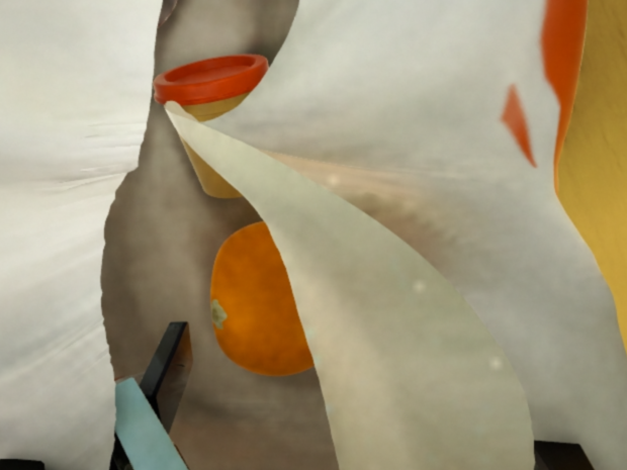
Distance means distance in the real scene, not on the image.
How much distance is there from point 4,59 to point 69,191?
3.3 centimetres

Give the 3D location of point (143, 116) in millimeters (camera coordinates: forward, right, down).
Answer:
(103, -46, -32)

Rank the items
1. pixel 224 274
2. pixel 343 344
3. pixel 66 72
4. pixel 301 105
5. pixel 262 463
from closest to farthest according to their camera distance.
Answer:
pixel 343 344, pixel 66 72, pixel 301 105, pixel 224 274, pixel 262 463

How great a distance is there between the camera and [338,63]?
0.369 feet

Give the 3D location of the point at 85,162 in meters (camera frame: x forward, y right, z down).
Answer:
(0.092, -0.055, -0.018)

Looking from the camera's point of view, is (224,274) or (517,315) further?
(224,274)

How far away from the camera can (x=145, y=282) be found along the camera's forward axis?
0.751 ft

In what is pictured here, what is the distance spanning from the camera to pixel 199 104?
0.148 meters

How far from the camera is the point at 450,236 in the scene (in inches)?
4.01

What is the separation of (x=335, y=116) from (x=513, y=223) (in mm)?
57

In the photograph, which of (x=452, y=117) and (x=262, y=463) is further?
(x=262, y=463)

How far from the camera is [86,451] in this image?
100 millimetres

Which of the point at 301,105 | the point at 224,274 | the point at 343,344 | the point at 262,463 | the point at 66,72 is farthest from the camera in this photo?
the point at 262,463

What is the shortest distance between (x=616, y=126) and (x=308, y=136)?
19.4cm

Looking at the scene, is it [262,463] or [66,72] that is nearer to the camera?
[66,72]

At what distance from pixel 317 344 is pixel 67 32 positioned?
0.312ft

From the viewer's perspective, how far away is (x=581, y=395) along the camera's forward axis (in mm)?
109

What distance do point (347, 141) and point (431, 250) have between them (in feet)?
0.125

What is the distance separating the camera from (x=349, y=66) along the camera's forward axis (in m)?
0.112

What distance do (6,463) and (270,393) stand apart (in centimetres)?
18.8

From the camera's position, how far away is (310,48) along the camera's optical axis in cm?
11.3

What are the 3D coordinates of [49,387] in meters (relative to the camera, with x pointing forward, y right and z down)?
(0.097, -0.066, 0.038)

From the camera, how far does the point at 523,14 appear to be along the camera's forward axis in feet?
0.314
